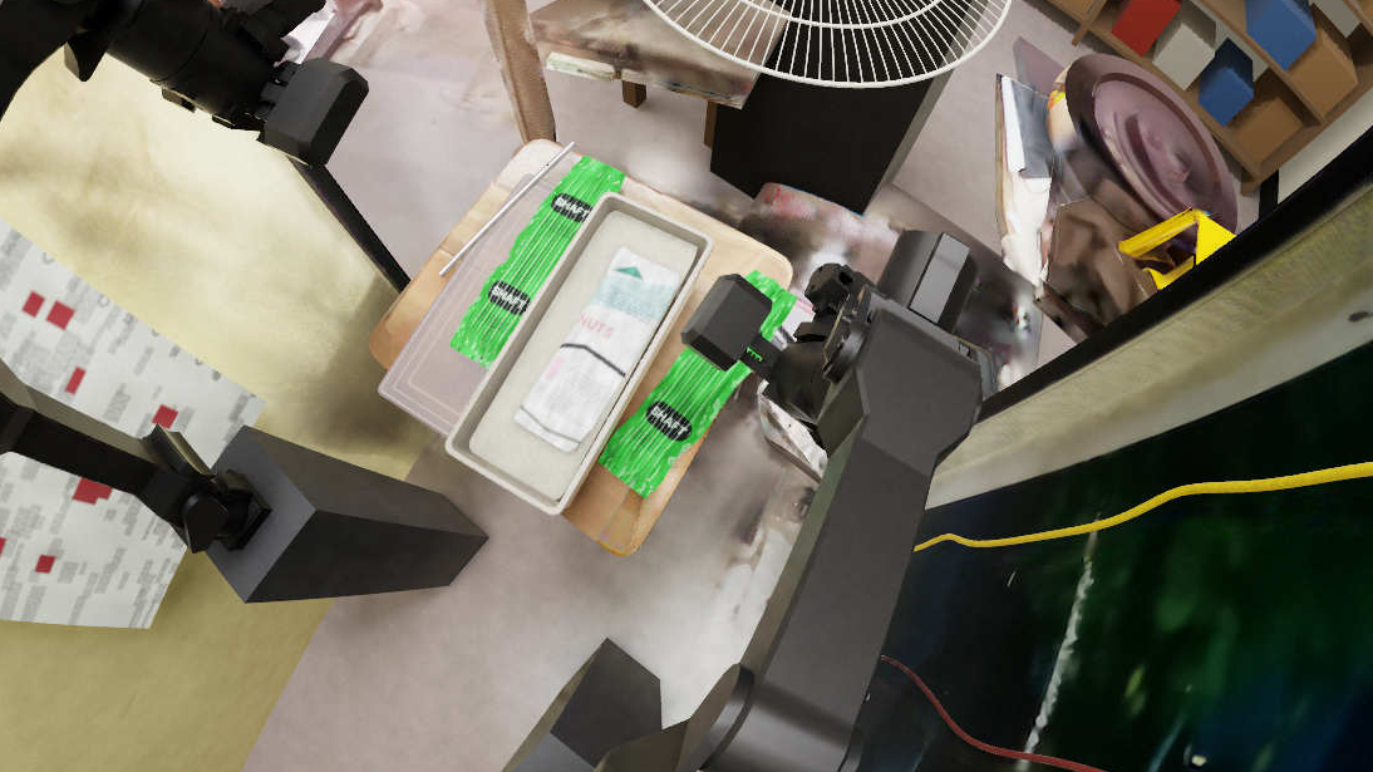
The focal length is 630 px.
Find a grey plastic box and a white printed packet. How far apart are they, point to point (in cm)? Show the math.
Grey plastic box: at (550, 286), depth ≈ 54.0 cm
White printed packet: at (591, 352), depth ≈ 53.2 cm
Difference in the image plane ≈ 6.8 cm
Depth difference = 54.0 − 53.2 = 0.8 cm
Total distance = √(difference in the image plane² + depth difference²) = √(6.8² + 0.8²) = 6.8 cm
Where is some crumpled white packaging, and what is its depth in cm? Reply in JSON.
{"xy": [1023, 122], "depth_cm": 45.8}
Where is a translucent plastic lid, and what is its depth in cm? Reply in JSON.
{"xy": [428, 383], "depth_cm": 59.2}
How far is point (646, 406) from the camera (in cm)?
58.9
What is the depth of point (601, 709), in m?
0.701
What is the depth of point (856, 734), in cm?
16.8
